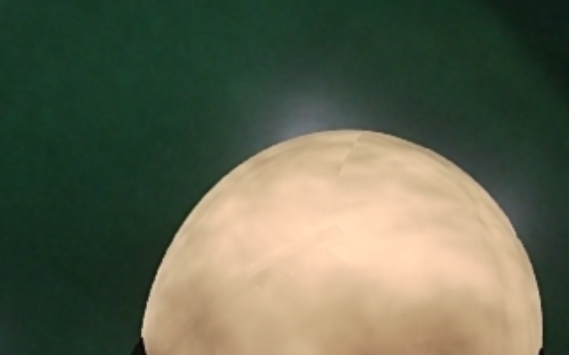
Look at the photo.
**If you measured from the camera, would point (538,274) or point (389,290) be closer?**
point (389,290)

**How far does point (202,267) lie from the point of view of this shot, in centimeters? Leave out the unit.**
14.1

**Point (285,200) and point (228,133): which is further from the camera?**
point (228,133)

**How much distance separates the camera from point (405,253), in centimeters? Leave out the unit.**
12.9

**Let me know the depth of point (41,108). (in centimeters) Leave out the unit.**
21.8

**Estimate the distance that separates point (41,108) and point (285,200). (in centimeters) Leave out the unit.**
10.7

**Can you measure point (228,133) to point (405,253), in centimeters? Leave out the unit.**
8.3

